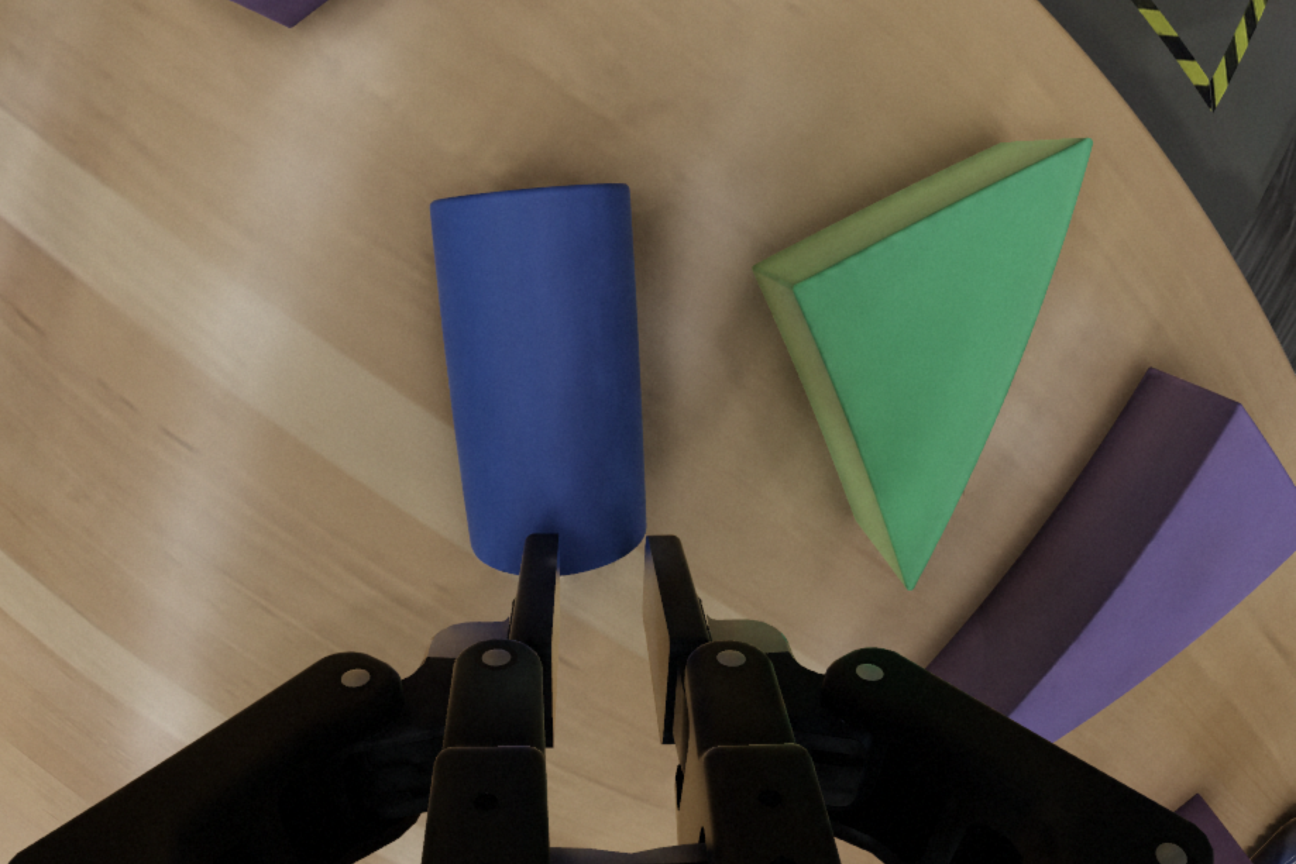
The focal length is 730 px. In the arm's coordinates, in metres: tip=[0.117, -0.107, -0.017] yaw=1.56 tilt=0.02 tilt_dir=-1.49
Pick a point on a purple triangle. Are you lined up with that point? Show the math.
Purple triangle: pixel (1076, 588)
Going straight down, the gripper lands at: (601, 543)
Offset right in the picture: about 0.125 m
Offset up in the picture: about -0.018 m
Picture right, in the arm's axes = (cos(yaw), sin(yaw)) = (cos(1.56), sin(1.56)) = (0.011, 1.000)
Picture up, in the arm's axes = (-sin(yaw), cos(yaw)) = (-1.000, 0.011)
Move = offset right * picture right + offset up * picture up = 0.125 * (0.011, 1.000) + (-0.018) * (-1.000, 0.011) = (0.019, 0.125) m
New position = tip + move = (0.117, -0.107) + (0.019, 0.125) = (0.136, 0.018) m
Length of the move = sqrt(0.019^2 + 0.125^2) = 0.126 m
Lined up (within 0.02 m)? 0.126 >= 0.02, so no
